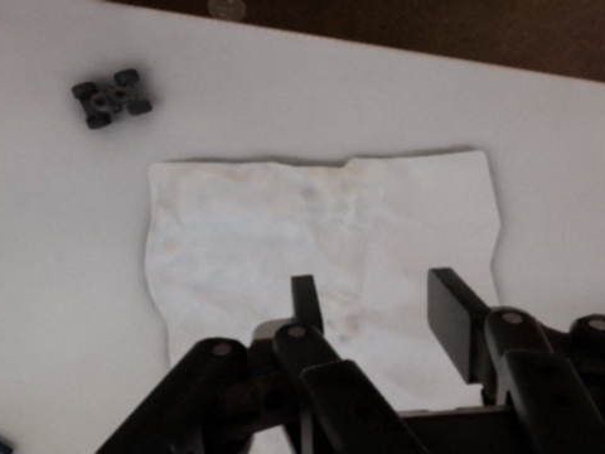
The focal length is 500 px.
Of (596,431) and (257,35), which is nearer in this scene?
(596,431)

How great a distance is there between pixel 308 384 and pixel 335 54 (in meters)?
0.225

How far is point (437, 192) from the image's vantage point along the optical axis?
0.296 metres

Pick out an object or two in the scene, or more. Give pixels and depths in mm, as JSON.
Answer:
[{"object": "small black wheeled toy", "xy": [95, 120], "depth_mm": 273}]

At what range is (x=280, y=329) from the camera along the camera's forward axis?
125mm

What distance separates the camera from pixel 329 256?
299mm

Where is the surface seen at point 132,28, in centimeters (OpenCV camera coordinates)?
(-9.4, -11.0, 27.6)

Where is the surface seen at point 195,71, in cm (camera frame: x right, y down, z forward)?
(-6.0, -8.8, 28.2)

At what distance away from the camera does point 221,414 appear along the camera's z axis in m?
0.114

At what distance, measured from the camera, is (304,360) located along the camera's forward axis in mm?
111

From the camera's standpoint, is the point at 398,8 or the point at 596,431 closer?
the point at 596,431

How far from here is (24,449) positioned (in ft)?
1.087

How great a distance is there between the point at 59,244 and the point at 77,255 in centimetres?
1.2

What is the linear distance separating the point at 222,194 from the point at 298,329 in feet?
0.574

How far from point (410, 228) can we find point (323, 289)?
64 mm

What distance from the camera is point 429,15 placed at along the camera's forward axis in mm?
1097

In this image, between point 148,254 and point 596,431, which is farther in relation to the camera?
point 148,254

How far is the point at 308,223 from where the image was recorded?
29.5 cm
